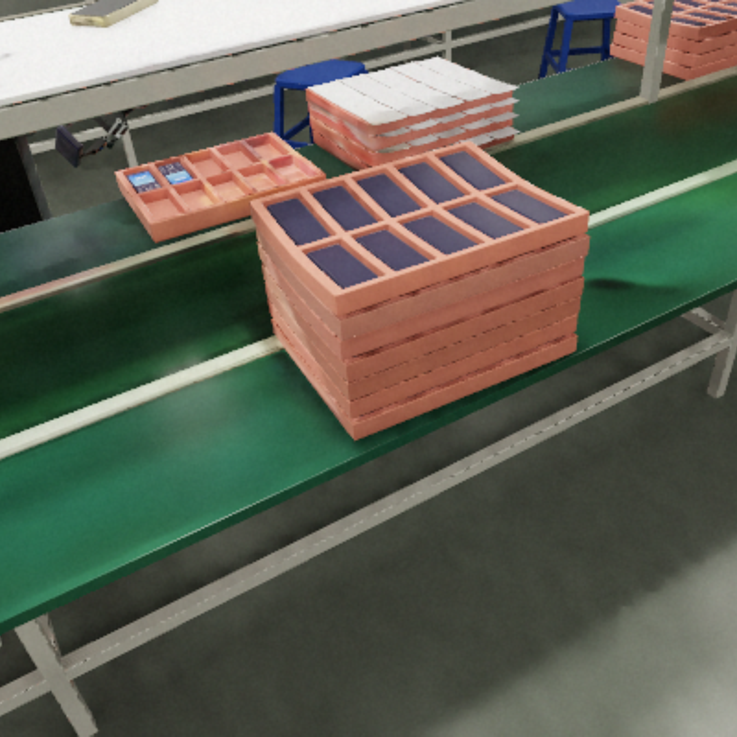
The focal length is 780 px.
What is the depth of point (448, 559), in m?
1.85
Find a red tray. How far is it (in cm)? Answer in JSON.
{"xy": [266, 159], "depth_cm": 186.4}
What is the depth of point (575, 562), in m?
1.82
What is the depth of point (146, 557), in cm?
98.5
